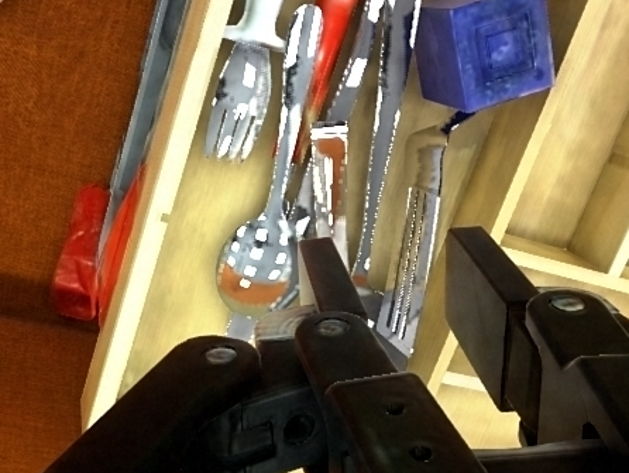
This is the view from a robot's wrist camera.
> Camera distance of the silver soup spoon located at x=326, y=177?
33.6cm
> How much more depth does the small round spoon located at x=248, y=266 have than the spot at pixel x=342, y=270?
20.4cm
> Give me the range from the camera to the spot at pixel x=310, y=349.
12.0cm
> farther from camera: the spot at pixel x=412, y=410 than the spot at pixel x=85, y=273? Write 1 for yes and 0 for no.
0
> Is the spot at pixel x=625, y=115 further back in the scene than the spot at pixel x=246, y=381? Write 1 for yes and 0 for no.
1
